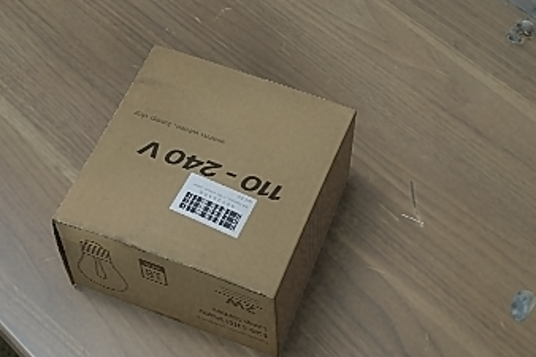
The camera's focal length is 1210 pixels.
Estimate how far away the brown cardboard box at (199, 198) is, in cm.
81.8
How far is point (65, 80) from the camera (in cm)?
93.2
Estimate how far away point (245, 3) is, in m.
0.964
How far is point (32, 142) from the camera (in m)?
0.903
